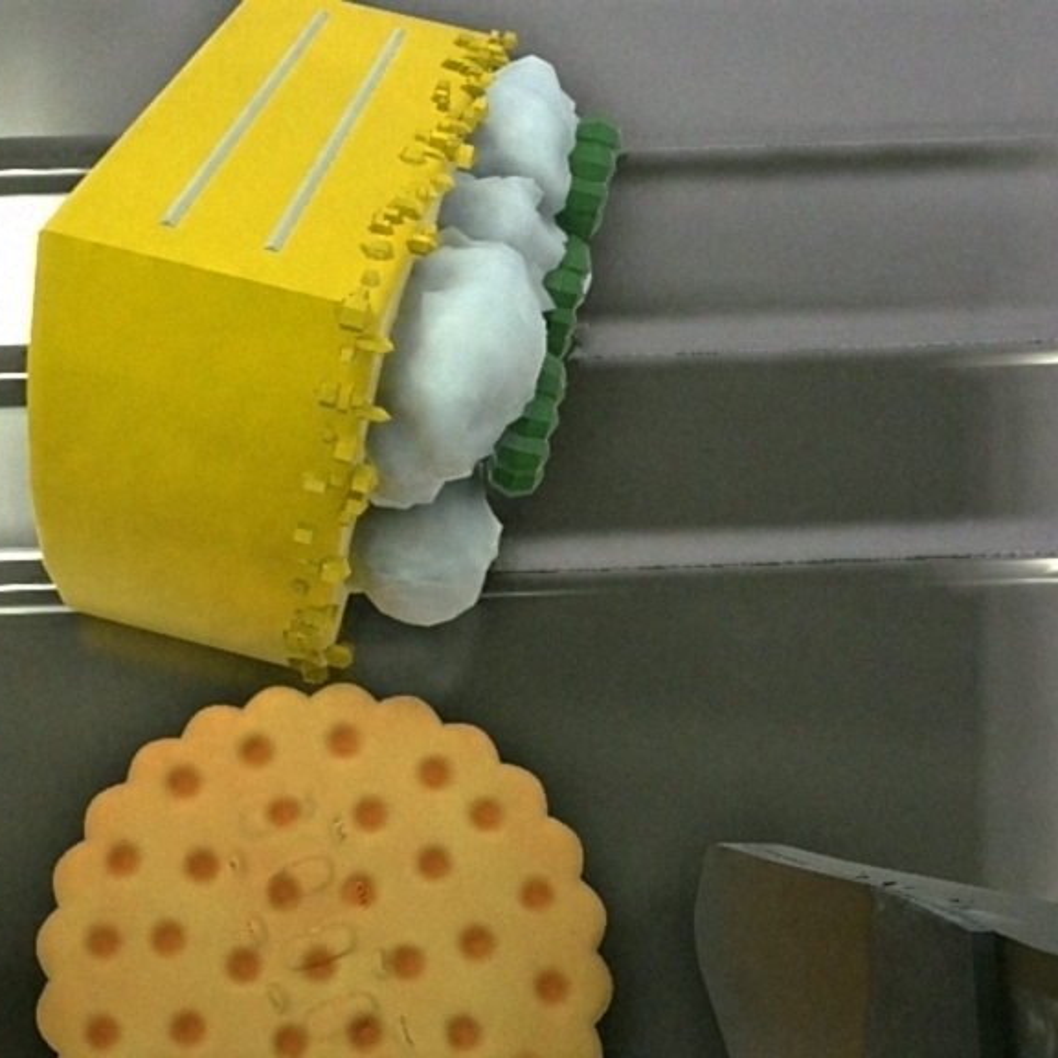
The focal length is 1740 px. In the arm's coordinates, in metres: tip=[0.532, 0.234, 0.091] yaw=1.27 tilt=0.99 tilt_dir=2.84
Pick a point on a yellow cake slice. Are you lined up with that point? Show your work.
Yellow cake slice: at (237, 280)
Spot straight below the gripper: (321, 827)
Gap right in the image ≈ -0.005 m
Gap up in the image ≈ 0.034 m
Image right, in the arm's axes = (cos(yaw), sin(yaw)) = (cos(1.27), sin(1.27)) = (0.296, 0.955)
Image up, in the arm's axes = (-sin(yaw), cos(yaw)) = (-0.955, 0.296)
Move = gap right × image right + gap up × image up = -0.005 × (0.296, 0.955) + 0.034 × (-0.955, 0.296) = (-0.034, 0.005) m
New position = tip + move = (0.532, 0.234) + (-0.034, 0.005) = (0.498, 0.239) m
Length of the move = √((-0.034)² + 0.005²) = 0.034 m
Lined up (within 0.02 m)? 0.034 ≥ 0.02, so no
